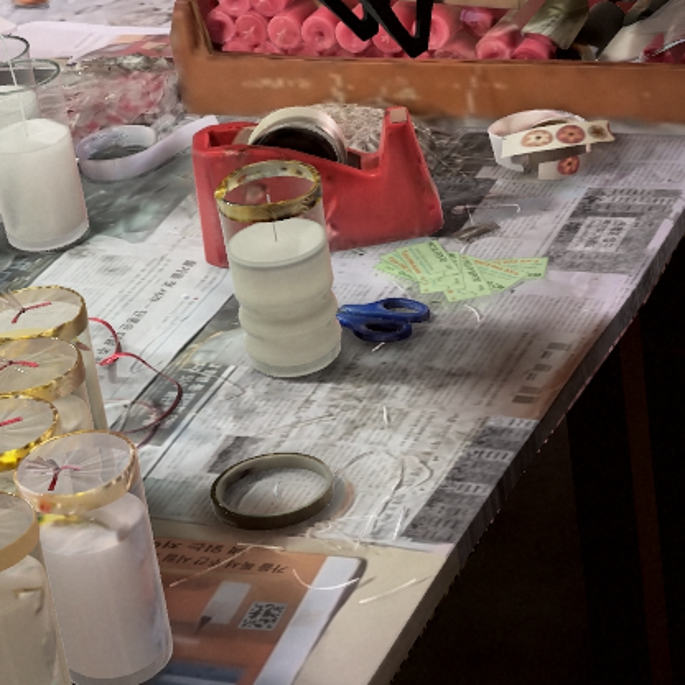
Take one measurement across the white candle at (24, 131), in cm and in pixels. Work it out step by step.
True span ~ 17.1 cm
Edges: (11, 61), (46, 250)
Span in pixels = sqrt((46 - 11)**2 + (250 - 61)**2) = 192 px
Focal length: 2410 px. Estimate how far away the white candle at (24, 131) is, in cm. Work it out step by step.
Depth = focal length * true span / span in pixels = 2410 * 17.1 / 192 = 214.6 cm
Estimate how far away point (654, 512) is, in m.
2.318
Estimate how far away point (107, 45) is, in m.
2.553
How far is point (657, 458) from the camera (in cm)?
286.9
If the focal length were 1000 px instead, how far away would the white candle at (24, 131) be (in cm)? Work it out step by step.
Depth = focal length * true span / span in pixels = 1000 * 17.1 / 192 = 89.1 cm
